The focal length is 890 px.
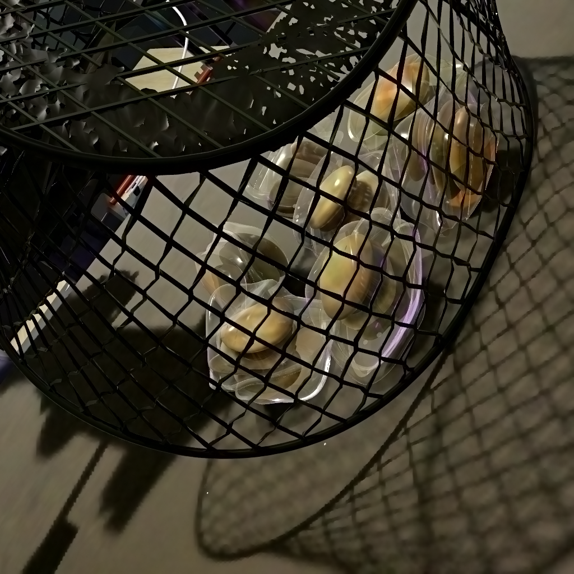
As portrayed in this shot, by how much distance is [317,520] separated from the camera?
0.250 meters

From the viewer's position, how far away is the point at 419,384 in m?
0.251

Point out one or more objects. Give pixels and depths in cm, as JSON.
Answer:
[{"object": "black basket", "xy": [206, 105], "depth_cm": 17.8}]

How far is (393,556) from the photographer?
0.218 metres

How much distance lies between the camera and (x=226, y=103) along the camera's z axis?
0.177 m

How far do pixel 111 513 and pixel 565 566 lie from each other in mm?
219

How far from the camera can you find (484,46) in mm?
345

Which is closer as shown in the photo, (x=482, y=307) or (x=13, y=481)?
(x=482, y=307)

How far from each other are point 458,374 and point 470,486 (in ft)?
0.121

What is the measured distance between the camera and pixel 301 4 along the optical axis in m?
0.185

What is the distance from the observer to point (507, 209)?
0.264 meters

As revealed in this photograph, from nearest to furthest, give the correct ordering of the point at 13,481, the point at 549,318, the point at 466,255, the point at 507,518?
1. the point at 507,518
2. the point at 549,318
3. the point at 466,255
4. the point at 13,481

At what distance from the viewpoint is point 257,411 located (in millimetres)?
237

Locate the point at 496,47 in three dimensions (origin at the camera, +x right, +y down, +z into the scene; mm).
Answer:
(60, -69, 256)

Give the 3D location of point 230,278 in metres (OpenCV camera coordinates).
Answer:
(-0.013, -0.002, 0.199)

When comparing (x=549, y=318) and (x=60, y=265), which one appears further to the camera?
(x=60, y=265)

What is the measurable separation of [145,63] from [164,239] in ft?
5.283

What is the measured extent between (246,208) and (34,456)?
0.563ft
